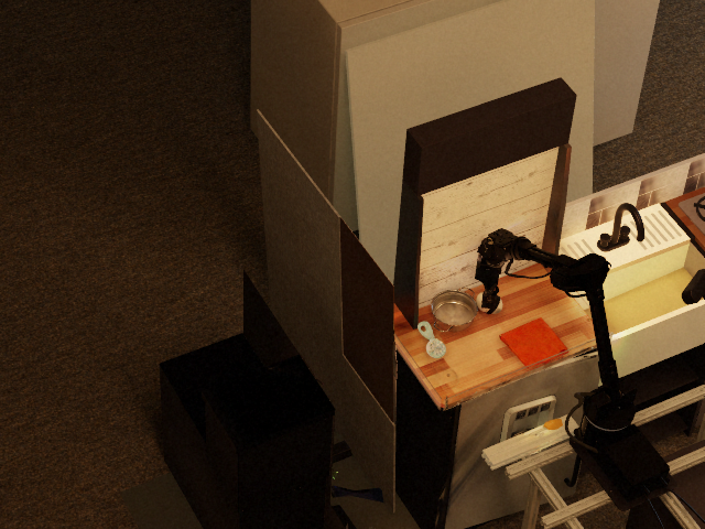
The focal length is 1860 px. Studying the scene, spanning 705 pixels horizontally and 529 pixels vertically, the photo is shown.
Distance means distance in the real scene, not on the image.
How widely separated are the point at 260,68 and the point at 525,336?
1.230 meters

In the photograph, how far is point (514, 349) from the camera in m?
3.715

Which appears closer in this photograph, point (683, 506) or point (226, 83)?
point (683, 506)

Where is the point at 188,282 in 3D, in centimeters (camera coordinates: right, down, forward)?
(-39.8, 4.4, 451.8)

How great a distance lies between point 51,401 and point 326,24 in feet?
3.485

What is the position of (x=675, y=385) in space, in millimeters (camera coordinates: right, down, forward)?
(714, 267, 4107)

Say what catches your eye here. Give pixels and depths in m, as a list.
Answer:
- silver metal pot [459, 313]: 3.783 m
- light green brush [433, 352]: 3.698 m

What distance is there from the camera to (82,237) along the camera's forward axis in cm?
460.6

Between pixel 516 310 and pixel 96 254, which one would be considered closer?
pixel 516 310

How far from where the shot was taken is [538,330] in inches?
147.79

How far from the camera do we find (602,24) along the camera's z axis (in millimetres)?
4516

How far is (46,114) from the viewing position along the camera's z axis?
490.5 cm

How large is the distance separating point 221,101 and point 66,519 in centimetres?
138.6

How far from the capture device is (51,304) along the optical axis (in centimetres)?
445.1

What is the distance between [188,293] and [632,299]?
1125 mm

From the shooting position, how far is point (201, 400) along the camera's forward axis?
3843 millimetres

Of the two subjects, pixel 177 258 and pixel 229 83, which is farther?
pixel 229 83

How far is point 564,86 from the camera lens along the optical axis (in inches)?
140.06
